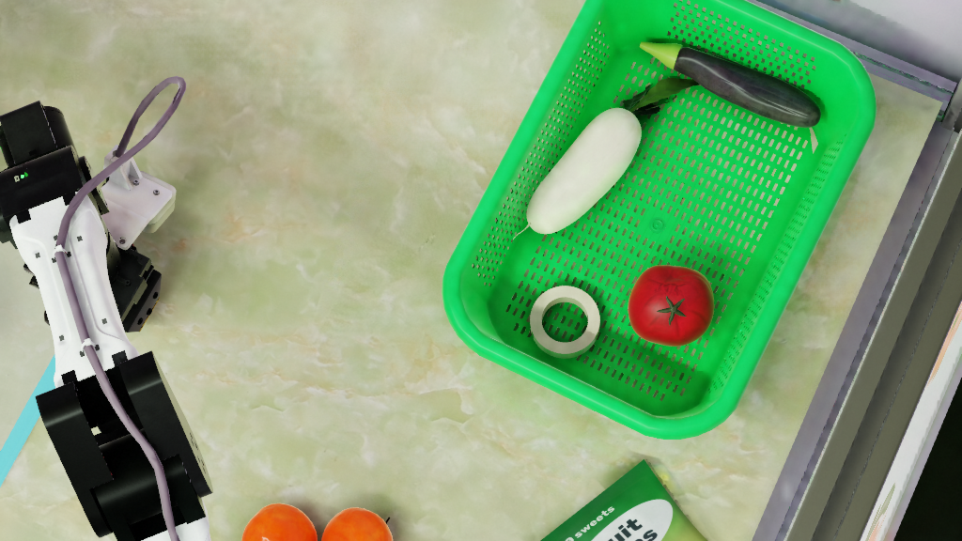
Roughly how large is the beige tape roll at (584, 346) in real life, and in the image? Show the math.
True span ≈ 6.3 cm
Edges: (565, 285), (565, 358)
Span in the image = 358 - 285 = 73 px
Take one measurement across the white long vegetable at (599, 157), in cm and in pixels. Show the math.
True span ≈ 5.0 cm
Edges: (577, 138), (621, 175)
Span in the image = sqrt((621 - 577)^2 + (175 - 138)^2) = 57 px
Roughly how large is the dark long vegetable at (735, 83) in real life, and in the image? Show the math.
True span ≈ 17.3 cm
Edges: (639, 45), (820, 117)
Span in the image = sqrt((820 - 639)^2 + (117 - 45)^2) = 195 px
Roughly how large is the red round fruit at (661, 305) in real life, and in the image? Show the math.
True span ≈ 7.2 cm
Edges: (628, 305), (713, 305)
Span in the image = 713 - 628 = 85 px
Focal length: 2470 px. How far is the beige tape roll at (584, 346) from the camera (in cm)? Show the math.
Depth = focal length * true span / span in the image = 2470 * 6.3 / 73 = 213.2 cm
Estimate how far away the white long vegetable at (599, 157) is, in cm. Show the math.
Depth = focal length * true span / span in the image = 2470 * 5.0 / 57 = 216.7 cm
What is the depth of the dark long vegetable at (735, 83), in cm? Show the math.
Depth = focal length * true span / span in the image = 2470 * 17.3 / 195 = 219.1 cm
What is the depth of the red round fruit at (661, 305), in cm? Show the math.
Depth = focal length * true span / span in the image = 2470 * 7.2 / 85 = 209.2 cm
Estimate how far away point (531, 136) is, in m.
2.079
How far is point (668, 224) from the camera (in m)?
2.153
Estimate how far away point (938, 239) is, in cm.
111.6
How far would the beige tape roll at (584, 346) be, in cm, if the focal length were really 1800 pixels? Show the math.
Depth = focal length * true span / span in the image = 1800 * 6.3 / 73 = 155.3 cm
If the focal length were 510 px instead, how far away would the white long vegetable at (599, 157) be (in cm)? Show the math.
Depth = focal length * true span / span in the image = 510 * 5.0 / 57 = 44.7 cm
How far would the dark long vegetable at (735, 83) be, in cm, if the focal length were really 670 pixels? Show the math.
Depth = focal length * true span / span in the image = 670 * 17.3 / 195 = 59.4 cm
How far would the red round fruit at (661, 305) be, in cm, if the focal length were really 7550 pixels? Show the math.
Depth = focal length * true span / span in the image = 7550 * 7.2 / 85 = 639.5 cm
